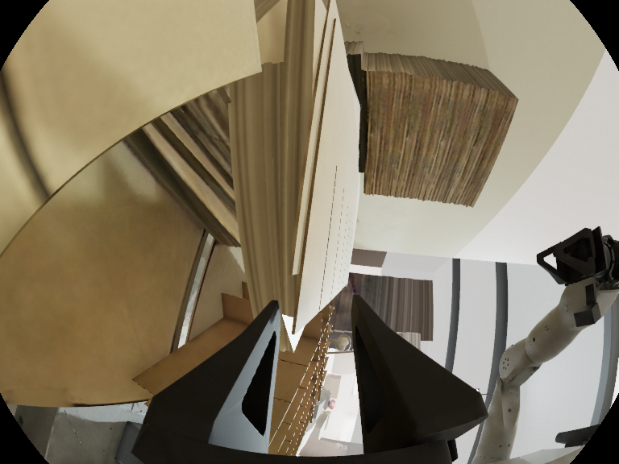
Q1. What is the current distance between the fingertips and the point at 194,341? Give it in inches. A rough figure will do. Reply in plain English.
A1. I estimate 13 inches.

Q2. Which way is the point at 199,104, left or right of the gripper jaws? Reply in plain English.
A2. My answer: left.

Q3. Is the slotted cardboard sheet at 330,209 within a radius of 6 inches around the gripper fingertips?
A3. yes

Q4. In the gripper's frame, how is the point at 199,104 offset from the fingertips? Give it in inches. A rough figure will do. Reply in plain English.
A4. You'd move 3 inches to the left, 4 inches up and 2 inches forward.

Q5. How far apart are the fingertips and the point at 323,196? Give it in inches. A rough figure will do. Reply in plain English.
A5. About 2 inches straight-line.

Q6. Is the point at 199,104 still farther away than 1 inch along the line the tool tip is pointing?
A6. yes

